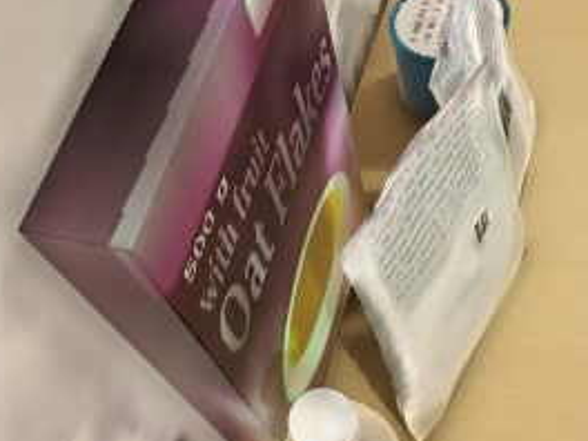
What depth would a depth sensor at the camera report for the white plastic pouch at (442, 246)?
16.6 inches
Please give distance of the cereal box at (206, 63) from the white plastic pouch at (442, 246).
7.8 inches
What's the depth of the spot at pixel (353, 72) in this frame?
27.9 inches
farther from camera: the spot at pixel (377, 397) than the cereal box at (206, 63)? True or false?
true
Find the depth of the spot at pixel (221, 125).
11.7 inches
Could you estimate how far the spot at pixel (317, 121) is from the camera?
16.7 inches
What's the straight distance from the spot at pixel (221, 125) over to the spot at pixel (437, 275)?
7.2 inches
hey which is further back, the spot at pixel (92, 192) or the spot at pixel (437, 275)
the spot at pixel (437, 275)
